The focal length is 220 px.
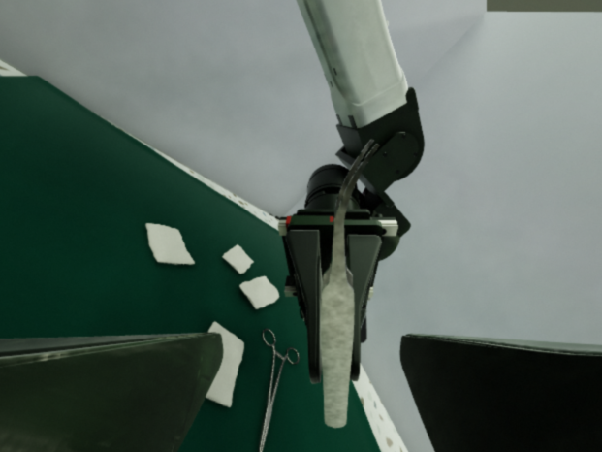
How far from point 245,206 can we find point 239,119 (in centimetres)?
22.6

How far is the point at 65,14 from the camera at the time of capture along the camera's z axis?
40.3 cm

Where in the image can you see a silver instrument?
[340, 306]

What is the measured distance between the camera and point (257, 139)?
24.95 inches

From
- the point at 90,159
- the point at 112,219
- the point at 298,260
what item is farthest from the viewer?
the point at 90,159

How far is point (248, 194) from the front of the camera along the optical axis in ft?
2.418

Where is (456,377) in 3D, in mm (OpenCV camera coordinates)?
(34, 33, 45)

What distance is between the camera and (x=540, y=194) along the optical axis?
1.252ft

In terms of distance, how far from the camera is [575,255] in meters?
0.324

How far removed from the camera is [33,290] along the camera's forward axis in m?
0.201

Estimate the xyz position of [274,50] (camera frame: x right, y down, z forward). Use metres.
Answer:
(-0.053, -0.402, 0.518)

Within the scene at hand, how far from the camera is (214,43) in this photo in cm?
47.9

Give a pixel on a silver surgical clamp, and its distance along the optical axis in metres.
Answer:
[268,404], 0.254 metres

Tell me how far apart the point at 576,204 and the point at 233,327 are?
1.995 feet

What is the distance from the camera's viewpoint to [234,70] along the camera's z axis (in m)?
0.518

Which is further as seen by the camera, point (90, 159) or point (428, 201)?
point (428, 201)

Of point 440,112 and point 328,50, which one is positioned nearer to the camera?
point 328,50

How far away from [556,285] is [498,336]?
0.127 metres

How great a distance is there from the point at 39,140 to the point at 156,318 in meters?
0.275
